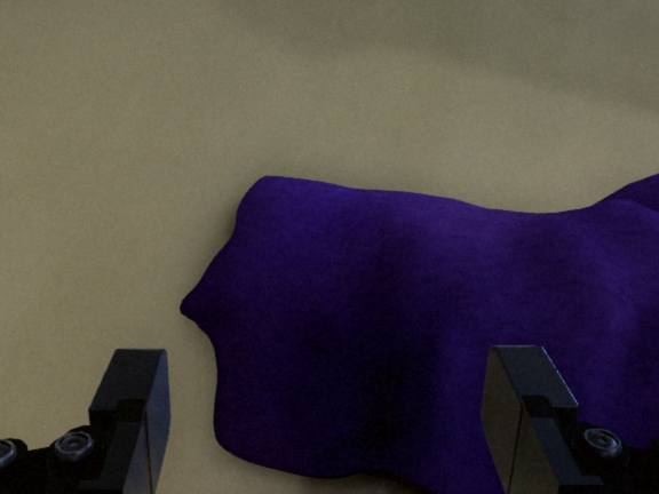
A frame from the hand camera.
<question>What depth would a depth sensor at the camera report for the surface at (24, 39) (cm)?</question>
<answer>29.3</answer>
<question>In this picture, how far from the camera is the surface at (139, 95) (cm)?</question>
<answer>27.0</answer>
<question>I'm trying to figure out if the surface at (290, 390) or the surface at (389, 178) is closer to the camera. Which?</question>
<answer>surface at (290, 390)</answer>
<question>Please give distance of the surface at (38, 272) from the surface at (139, 95). Use cm.</question>
<answer>8.6</answer>
